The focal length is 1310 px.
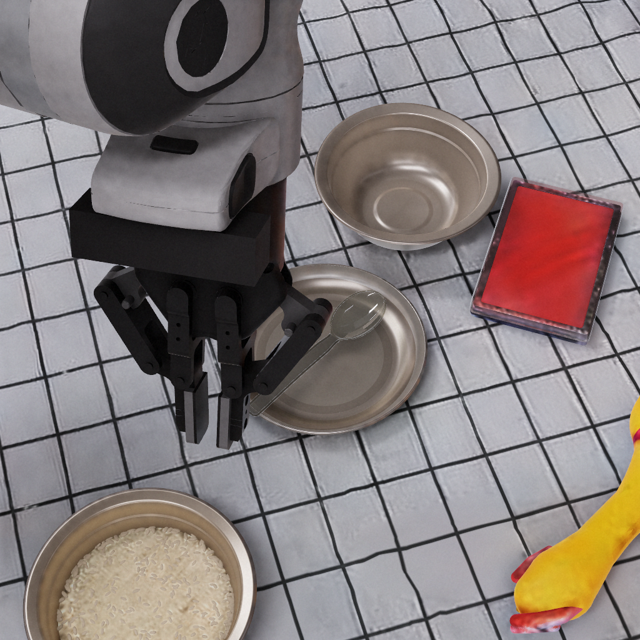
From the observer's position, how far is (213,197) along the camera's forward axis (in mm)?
575

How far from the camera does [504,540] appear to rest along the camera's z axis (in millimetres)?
822

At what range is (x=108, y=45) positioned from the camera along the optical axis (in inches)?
19.52

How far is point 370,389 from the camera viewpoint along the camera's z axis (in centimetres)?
88.6

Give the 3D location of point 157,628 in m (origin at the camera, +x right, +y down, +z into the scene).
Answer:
(-0.096, 0.182, 0.769)

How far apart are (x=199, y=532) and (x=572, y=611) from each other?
0.227m

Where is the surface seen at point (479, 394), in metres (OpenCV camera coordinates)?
(0.108, 0.050, 0.884)

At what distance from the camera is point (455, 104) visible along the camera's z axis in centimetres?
103.7

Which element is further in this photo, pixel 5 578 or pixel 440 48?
pixel 440 48

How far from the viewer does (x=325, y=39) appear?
107.9 cm

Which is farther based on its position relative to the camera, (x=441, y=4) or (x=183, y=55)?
(x=441, y=4)

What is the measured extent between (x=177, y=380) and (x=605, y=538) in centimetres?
27.9

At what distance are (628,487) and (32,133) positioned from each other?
0.529 m

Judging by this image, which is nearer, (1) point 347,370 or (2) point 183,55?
(2) point 183,55

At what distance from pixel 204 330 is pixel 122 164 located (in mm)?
139

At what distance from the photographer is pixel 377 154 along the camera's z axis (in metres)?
0.988

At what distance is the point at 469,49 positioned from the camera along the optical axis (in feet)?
3.519
